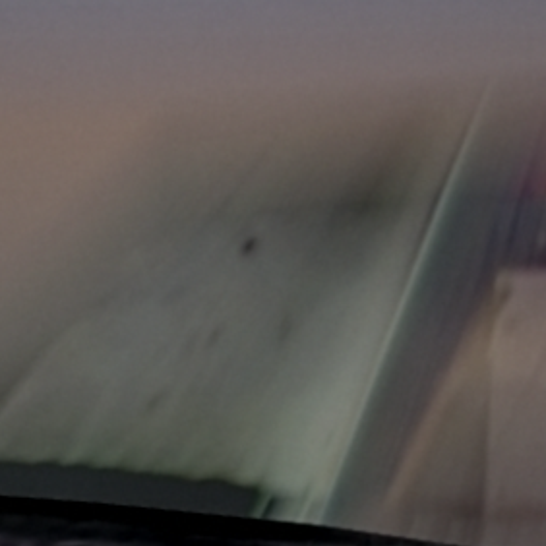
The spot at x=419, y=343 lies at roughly 11.8 inches from the camera.
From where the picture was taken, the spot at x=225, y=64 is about 11.5 inches away.
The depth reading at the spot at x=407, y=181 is 11.7 inches.
